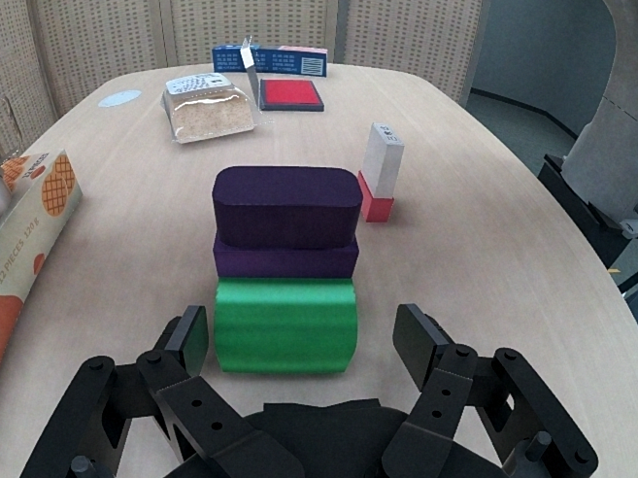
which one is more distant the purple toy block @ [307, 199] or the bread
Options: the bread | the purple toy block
the bread
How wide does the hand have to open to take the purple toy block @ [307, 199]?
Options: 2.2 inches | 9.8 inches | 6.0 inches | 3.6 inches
2.2 inches
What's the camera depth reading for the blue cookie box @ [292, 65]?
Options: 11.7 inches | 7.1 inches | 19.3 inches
19.3 inches
